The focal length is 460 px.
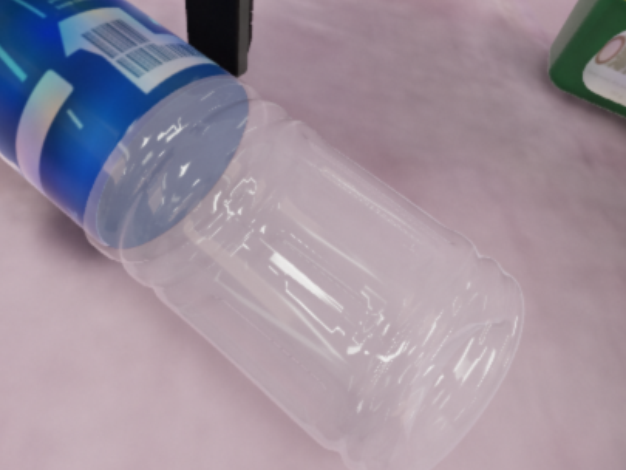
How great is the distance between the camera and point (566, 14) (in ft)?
1.204

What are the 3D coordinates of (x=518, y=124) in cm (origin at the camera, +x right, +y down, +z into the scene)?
(11.6, -6.4, 25.9)

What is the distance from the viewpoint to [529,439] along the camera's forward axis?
0.521 ft

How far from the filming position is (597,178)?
25.1 centimetres

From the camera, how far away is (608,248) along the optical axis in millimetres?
222

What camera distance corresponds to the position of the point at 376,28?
0.274 m

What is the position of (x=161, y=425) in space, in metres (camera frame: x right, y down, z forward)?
(-0.041, 0.051, 0.130)

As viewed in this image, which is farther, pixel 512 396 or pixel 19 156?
pixel 512 396

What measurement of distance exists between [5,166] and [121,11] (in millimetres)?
74

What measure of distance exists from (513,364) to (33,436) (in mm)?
152

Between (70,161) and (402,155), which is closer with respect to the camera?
(70,161)

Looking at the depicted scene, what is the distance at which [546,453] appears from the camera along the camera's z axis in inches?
6.22

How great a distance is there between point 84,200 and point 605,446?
182mm

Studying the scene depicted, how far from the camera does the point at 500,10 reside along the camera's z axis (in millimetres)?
337

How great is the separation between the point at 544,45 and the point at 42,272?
1.126ft

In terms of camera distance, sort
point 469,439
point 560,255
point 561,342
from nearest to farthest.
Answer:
point 469,439, point 561,342, point 560,255

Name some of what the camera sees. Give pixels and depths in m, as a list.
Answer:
- clear plastic bottle [275, 218]: 0.105 m
- yellow lidded box [606, 64]: 0.264 m

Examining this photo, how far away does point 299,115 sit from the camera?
212mm
